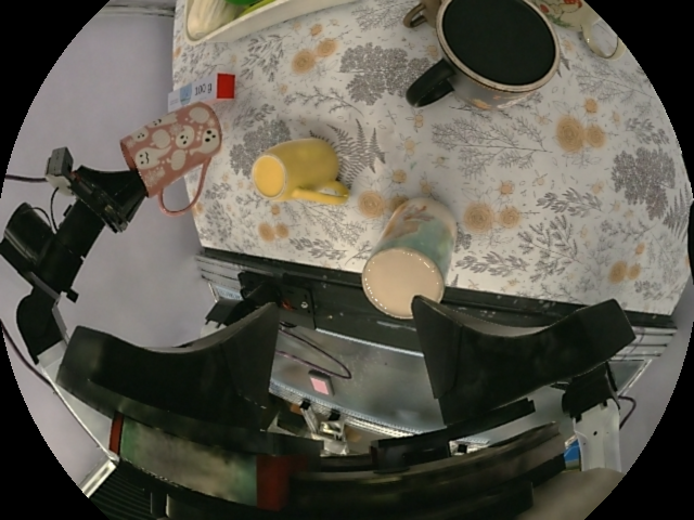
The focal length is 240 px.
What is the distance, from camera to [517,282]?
0.287 metres

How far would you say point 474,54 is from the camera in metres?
0.119

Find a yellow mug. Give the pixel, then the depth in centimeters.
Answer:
[310,165], 26.6 centimeters

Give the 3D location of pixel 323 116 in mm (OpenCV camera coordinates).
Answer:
(-32, -199, 295)

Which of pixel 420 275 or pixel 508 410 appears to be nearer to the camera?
pixel 508 410

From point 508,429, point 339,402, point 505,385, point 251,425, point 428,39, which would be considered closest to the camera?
point 505,385

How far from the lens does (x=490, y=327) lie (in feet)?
0.249

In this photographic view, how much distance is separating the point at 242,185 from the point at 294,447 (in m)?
0.458

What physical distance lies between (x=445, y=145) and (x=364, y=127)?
105 mm

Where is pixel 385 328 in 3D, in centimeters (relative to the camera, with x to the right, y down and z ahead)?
(7.0, 12.4, 42.3)

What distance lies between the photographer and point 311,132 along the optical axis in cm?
31.4

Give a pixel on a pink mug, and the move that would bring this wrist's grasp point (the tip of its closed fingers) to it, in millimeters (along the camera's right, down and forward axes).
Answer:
(177,139), offset (-188, -157, 61)

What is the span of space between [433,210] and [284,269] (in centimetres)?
32.4

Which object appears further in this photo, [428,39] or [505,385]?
[428,39]

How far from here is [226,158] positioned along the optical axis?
0.398 metres

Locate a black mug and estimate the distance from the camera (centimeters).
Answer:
(498, 38), 10.2 centimeters

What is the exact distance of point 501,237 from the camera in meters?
0.274

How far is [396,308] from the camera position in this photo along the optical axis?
0.731ft

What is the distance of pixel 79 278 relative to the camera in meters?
0.292

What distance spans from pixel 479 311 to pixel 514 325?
0.070m
